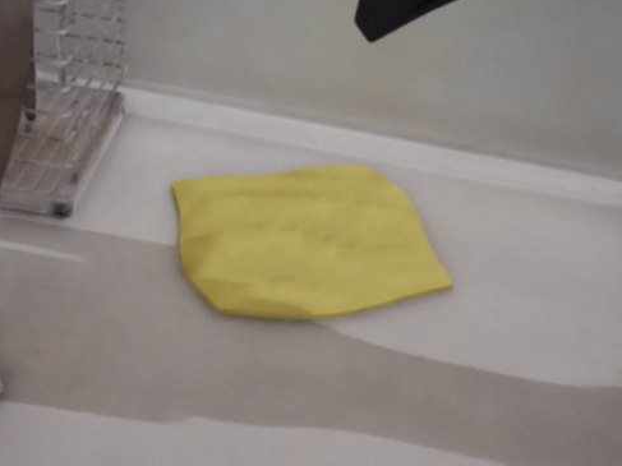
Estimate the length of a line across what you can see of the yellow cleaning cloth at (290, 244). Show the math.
Physical size ≈ 16.4 cm
Opposite edges: (180, 255), (425, 232)
Size in the image = √((425 - 180)² + (255 - 232)²) = 246 px
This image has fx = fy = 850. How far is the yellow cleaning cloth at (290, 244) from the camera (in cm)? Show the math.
Distance from the camera = focal length · physical size / size in the image = 850 · 16.4 / 246 = 56.7 cm
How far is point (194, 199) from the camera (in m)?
0.581
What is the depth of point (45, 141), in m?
0.608
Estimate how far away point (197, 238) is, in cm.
54.3
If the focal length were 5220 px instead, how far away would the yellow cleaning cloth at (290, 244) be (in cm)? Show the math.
Distance from the camera = focal length · physical size / size in the image = 5220 · 16.4 / 246 = 348.0 cm
